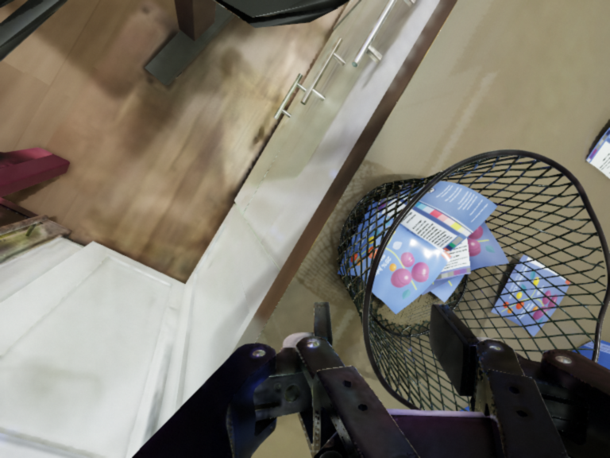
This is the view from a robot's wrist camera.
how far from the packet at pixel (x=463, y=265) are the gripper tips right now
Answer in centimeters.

15.6 centimeters.

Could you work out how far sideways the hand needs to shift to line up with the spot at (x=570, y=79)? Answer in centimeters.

Right: 21.3 centimeters.

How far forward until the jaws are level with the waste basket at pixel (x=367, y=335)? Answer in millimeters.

15 millimeters.

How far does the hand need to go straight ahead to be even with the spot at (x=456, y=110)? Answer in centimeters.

16.4 centimeters.

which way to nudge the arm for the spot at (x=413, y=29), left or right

Right.

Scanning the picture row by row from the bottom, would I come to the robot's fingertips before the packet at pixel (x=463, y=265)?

Yes.

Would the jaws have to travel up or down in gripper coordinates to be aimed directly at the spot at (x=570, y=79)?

Up.

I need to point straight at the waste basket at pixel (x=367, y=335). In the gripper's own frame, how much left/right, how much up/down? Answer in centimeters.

Left: 0.2 centimeters, down: 1.7 centimeters.

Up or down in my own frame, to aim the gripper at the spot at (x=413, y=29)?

Up.

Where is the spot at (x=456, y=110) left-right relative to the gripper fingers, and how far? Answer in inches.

Right: 3.6 inches.

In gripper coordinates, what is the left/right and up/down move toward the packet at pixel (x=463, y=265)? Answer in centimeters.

Right: 9.4 centimeters, down: 1.1 centimeters.

